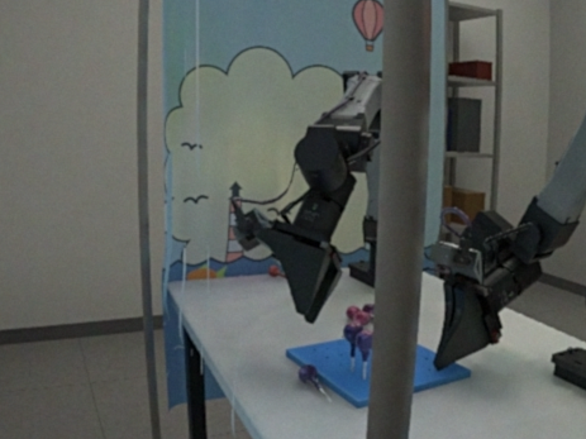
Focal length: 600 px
Question: Tell me the distance from the viewpoint to point (453,396).
Answer: Point (453,396) sits about 740 mm away.

Question: Depth check: is point (366,216) in front of point (563,352) from the camera's point of view? Reply YES or NO.
Answer: NO

Question: is the camera less than 1000 mm away from point (522,383)
Reply YES or NO.
Answer: YES

Question: From this vantage point, how far off is point (329,373)?
Answer: It's about 791 mm away.

Question: Between point (563,352) and point (366,216), what's the distance?
Answer: Approximately 518 mm.

Question: please estimate depth for point (405,129)
Answer: 257 mm, roughly.

